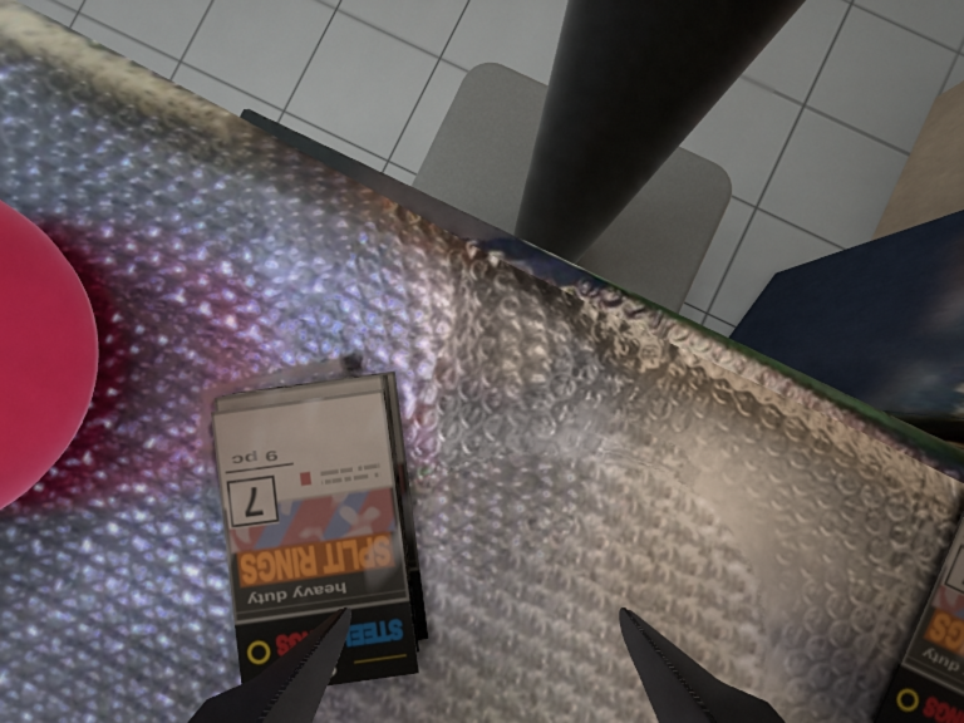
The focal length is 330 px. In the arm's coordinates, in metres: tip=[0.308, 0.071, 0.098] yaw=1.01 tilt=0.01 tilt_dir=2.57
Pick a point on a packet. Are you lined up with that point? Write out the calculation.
Packet: at (413, 562)
Where the gripper would land: (483, 538)
Offset right in the picture ~ -0.029 m
Offset up in the picture ~ -0.009 m
Picture right, in the arm's axes = (cos(yaw), sin(yaw)) = (cos(1.01), sin(1.01)) = (0.532, 0.847)
Picture up, in the arm's axes = (-sin(yaw), cos(yaw)) = (-0.847, 0.532)
Move = offset right * picture right + offset up * picture up = -0.029 * (0.532, 0.847) + (-0.009) * (-0.847, 0.532) = (-0.008, -0.029) m
Target = tip + move = (0.308, 0.071) + (-0.008, -0.029) = (0.300, 0.042) m
Length of the move = sqrt((-0.008)**2 + (-0.029)**2) = 0.030 m
Lined up (within 0.02 m)? 0.030 >= 0.02, so no
